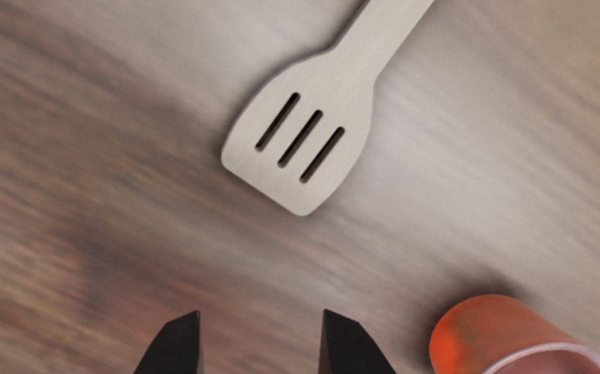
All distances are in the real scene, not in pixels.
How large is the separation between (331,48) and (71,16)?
0.279 feet

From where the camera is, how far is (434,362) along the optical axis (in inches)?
8.32

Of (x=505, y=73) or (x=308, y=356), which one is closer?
(x=505, y=73)

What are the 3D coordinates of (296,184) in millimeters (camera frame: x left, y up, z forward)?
(2, 1, 174)

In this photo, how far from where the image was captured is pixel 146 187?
17.5 centimetres

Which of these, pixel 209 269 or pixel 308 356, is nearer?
pixel 209 269

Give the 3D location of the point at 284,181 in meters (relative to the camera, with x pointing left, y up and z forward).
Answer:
(0.006, 0.002, 0.173)

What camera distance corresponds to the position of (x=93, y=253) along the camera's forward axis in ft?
0.594

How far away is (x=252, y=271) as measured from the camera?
196 millimetres

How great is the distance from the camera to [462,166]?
195 mm

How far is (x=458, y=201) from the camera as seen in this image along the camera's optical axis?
200mm

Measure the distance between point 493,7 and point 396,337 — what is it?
0.139 metres

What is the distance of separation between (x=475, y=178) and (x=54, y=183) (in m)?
0.159

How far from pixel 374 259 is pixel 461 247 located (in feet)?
0.121

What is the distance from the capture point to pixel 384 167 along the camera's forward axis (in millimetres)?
189

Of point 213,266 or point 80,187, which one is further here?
point 213,266

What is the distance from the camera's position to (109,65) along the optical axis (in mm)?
157
